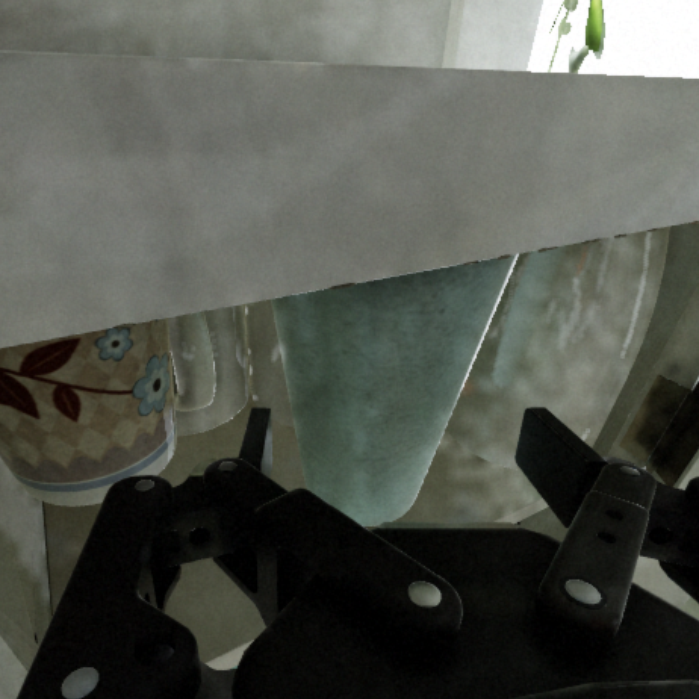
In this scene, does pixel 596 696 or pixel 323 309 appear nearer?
pixel 596 696

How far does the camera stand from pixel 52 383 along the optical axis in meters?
0.15

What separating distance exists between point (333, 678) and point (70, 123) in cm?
8.5

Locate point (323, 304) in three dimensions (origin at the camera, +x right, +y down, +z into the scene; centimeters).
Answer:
(-0.8, -1.2, 13.8)

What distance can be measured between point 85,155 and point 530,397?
8.92 inches

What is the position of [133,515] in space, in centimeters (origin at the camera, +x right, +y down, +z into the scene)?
(-4.5, 3.5, 8.9)

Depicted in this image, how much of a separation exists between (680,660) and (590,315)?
178 millimetres

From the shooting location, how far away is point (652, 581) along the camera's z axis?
0.934ft

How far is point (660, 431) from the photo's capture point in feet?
0.84

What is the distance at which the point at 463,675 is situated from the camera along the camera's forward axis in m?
0.06

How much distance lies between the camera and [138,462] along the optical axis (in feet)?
0.60

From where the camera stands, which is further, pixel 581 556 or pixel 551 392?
pixel 551 392

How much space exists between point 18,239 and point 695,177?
176 millimetres

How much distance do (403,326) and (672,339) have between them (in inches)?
7.32

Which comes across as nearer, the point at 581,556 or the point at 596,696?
the point at 596,696

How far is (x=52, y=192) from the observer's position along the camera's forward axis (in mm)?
66

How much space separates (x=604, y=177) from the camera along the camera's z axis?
0.13 meters

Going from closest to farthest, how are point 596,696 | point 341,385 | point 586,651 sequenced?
point 596,696, point 586,651, point 341,385

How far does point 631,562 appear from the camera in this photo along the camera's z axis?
0.08m

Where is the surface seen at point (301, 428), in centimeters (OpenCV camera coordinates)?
(-2.0, 3.4, 18.2)

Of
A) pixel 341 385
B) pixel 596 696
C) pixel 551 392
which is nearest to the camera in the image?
pixel 596 696

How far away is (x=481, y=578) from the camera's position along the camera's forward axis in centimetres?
8.1

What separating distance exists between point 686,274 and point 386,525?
0.24 meters
